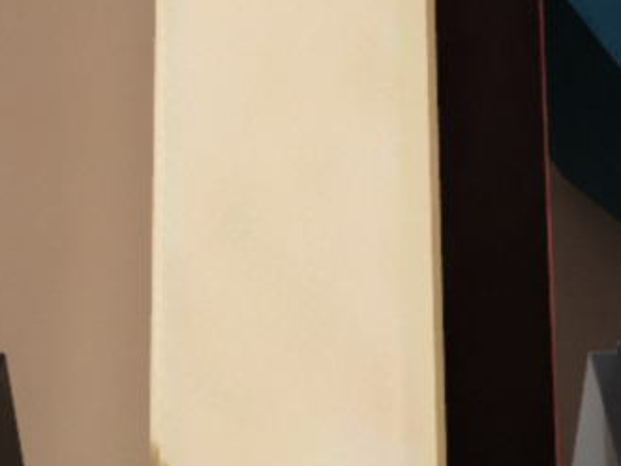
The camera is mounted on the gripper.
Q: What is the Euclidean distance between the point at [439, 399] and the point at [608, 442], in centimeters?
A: 2.2 centimetres
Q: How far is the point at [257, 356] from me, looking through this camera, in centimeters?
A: 15.3 centimetres
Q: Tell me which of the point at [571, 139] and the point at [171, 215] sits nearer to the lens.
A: the point at [171, 215]
